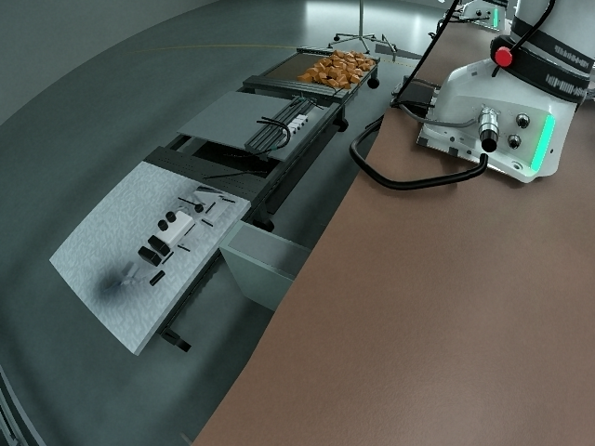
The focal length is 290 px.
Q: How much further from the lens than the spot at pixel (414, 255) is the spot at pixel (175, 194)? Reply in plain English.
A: The spot at pixel (175, 194) is 80.5 cm farther back.
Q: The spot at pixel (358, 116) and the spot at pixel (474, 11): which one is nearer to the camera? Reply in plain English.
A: The closer one is the spot at pixel (474, 11).
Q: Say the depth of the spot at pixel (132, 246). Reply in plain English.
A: I'd estimate 91.3 cm.
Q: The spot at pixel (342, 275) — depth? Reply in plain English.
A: Its depth is about 24.5 cm.
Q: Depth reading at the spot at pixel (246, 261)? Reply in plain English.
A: It's about 76.7 cm away.
